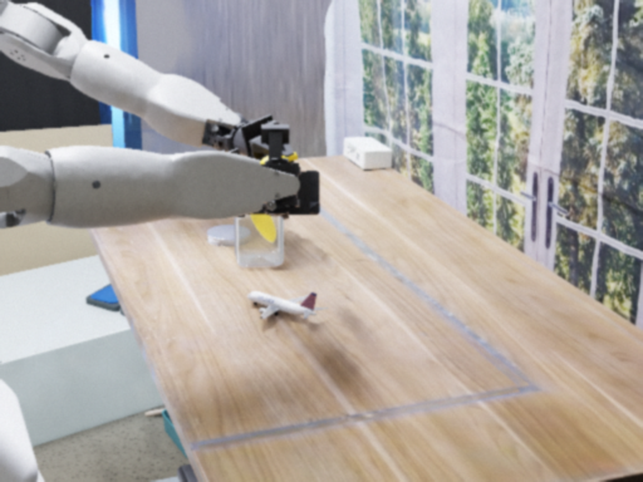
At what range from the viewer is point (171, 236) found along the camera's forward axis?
2.04 m

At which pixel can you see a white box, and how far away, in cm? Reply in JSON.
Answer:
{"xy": [371, 160], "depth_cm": 248.7}

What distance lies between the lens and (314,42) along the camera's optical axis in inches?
149.11

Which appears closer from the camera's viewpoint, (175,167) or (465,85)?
(175,167)

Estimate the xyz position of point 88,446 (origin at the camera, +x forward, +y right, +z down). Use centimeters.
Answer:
(299.3, -65.4, 57.7)

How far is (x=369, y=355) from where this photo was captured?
155.2 cm

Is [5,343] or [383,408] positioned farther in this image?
[5,343]

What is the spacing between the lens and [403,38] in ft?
7.65

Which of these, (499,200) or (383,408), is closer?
(383,408)

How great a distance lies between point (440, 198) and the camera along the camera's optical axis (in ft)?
7.53

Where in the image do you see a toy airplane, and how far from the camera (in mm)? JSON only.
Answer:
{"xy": [294, 308], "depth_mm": 1663}

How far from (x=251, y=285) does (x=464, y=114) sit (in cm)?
61.1

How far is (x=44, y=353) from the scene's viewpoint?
2923mm

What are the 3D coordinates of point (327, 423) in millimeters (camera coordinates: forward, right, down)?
(1361, 7, 233)

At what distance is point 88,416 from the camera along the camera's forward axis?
3.07 m

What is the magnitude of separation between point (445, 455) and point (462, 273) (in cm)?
62.4

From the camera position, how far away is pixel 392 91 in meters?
2.46

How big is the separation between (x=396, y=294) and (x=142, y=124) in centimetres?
208.8

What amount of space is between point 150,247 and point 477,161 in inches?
26.06
